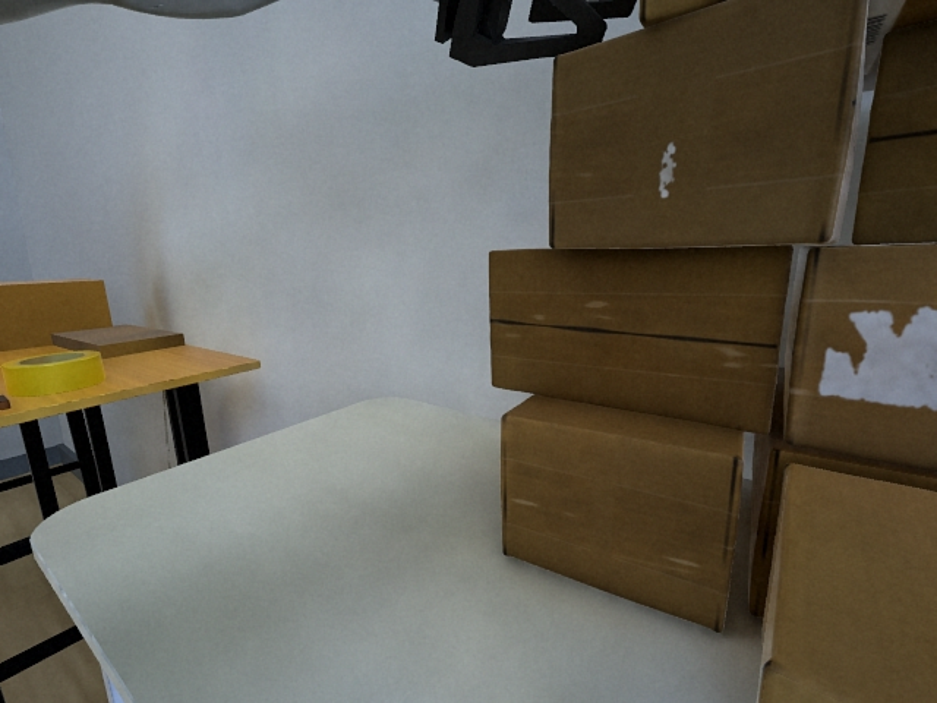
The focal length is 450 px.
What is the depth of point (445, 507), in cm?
35.9
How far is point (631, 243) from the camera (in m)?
0.23
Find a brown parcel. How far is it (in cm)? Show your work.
Position in the image: (643, 481)
Endpoints: (500, 491), (737, 532)
Apparent span = sqrt((737 - 500)^2 + (532 - 491)^2) = 241 px
Physical span ≈ 13.0 cm
Depth = focal length * physical span / apparent span = 450 * 13.0 / 241 = 24.3 cm
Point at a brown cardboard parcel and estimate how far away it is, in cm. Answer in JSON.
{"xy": [764, 90], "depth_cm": 18.6}
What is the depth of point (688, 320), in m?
0.25
